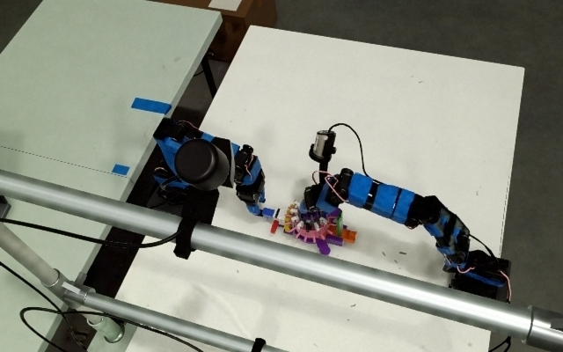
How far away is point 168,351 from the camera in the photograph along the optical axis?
3.522 ft

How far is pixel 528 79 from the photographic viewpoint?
227.9cm

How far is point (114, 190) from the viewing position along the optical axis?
1295mm

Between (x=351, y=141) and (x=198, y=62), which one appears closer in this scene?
(x=351, y=141)

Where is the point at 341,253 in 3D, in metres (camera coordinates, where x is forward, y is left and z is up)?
(1.148, -0.130, -0.167)

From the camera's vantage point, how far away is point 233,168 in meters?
0.516

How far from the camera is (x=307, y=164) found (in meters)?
1.279

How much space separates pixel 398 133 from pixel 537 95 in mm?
1242

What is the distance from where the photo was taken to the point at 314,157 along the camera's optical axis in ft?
3.321

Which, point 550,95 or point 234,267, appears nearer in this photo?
point 234,267

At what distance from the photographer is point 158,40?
1561 mm

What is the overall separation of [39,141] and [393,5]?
184.8cm

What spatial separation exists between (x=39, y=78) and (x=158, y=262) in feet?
2.377

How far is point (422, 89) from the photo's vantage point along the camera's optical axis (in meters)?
1.365

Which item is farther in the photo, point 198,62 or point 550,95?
point 550,95

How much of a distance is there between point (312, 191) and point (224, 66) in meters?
1.631

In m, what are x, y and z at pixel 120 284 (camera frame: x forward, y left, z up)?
(1.966, 0.598, -0.403)

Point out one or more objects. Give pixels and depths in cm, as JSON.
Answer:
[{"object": "cylinder", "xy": [324, 222], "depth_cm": 108.7}]
